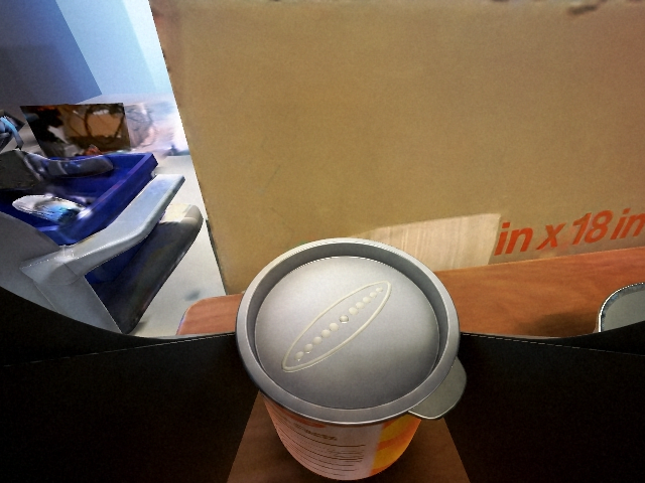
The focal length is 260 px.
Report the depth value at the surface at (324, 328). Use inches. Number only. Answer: 3.2
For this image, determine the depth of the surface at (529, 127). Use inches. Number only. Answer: 7.1
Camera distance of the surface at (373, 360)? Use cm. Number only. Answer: 7.3
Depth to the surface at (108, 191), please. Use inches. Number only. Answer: 21.8
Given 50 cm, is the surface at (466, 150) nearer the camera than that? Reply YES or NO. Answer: YES
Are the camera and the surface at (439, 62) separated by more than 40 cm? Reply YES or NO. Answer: NO
